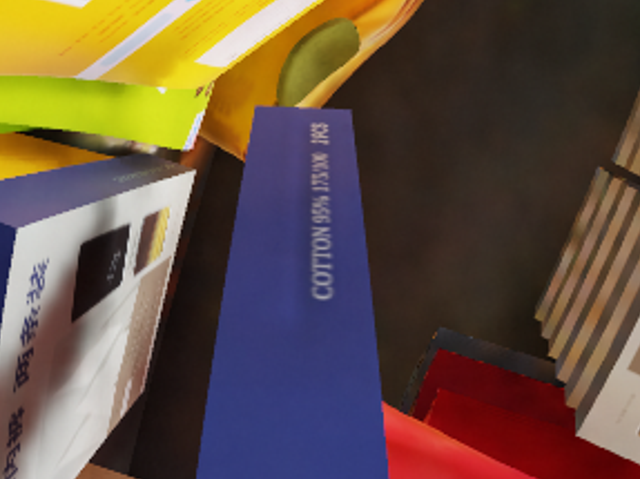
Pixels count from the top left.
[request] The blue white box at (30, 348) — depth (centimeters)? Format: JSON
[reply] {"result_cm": 19.8}
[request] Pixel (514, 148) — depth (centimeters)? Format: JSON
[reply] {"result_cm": 52.0}
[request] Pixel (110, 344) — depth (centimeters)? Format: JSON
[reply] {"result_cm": 29.0}
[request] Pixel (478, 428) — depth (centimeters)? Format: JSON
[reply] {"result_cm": 39.8}
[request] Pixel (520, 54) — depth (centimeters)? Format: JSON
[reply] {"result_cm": 50.2}
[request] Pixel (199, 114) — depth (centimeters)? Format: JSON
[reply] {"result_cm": 36.8}
